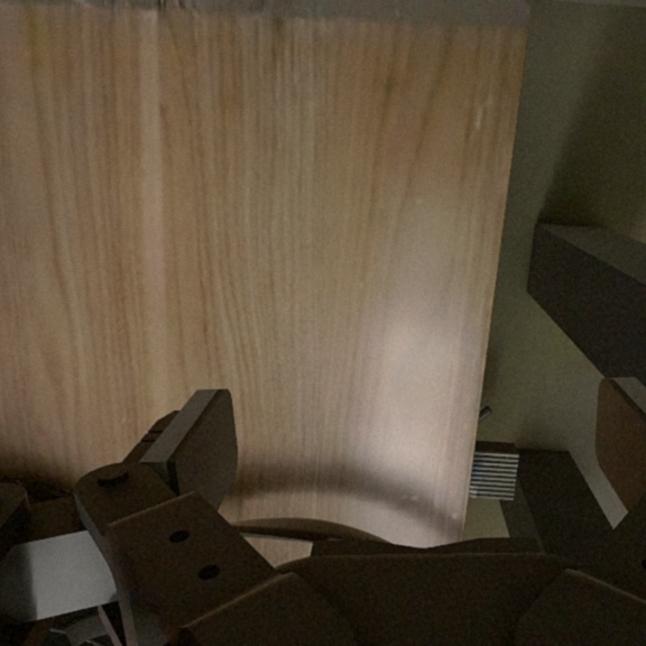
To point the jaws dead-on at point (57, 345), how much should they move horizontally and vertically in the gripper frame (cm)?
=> Left: 23.2 cm / down: 6.9 cm.
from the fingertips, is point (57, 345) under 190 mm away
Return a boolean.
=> False
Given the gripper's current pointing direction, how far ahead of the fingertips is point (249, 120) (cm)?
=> 24.9 cm.
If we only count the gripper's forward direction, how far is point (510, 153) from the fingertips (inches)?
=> 9.9 in.
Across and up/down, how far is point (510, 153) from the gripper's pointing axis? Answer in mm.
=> Right: 65 mm / up: 57 mm.
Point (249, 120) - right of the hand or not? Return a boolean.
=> False
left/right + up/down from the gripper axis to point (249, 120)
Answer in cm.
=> Left: 9.3 cm / up: 7.6 cm.
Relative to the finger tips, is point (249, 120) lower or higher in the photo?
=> Higher.
